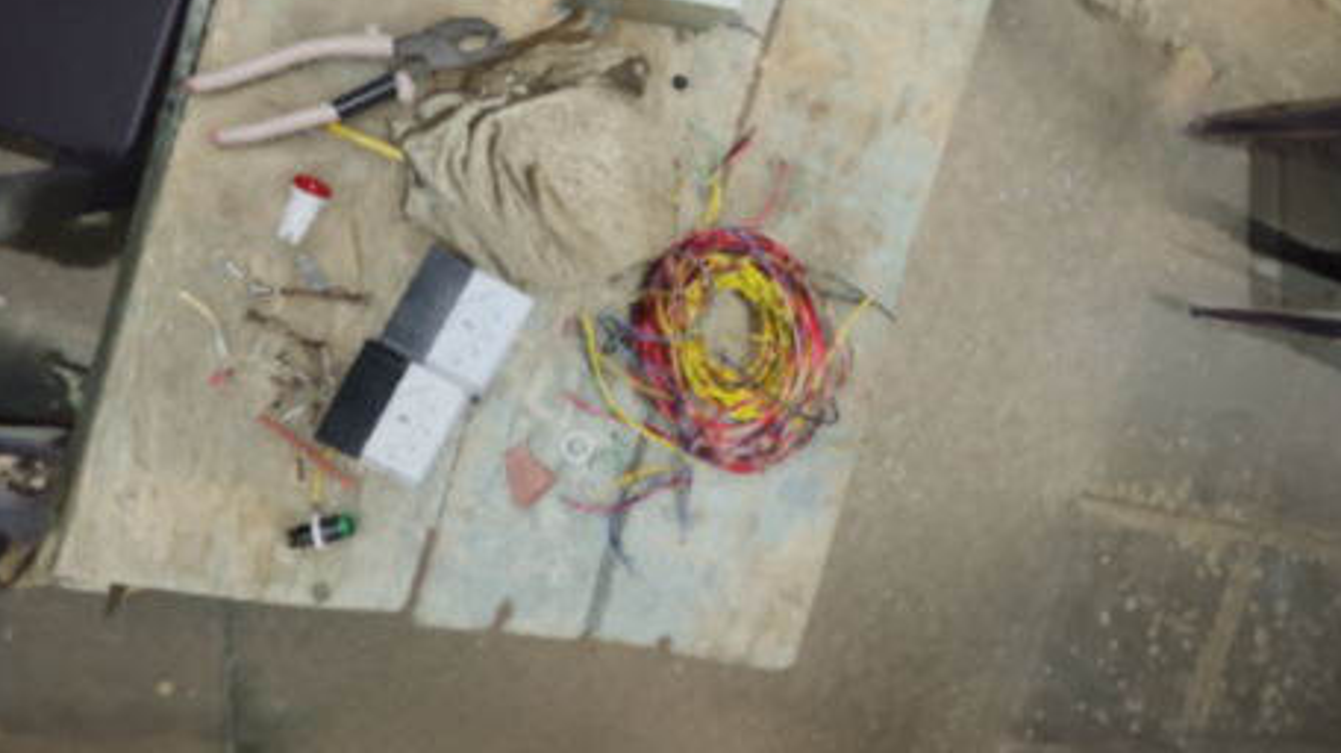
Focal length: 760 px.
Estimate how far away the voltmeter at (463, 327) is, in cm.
57.2
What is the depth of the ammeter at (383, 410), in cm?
56.8
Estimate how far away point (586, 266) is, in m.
0.620
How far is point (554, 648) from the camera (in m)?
1.501
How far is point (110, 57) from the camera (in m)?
0.764
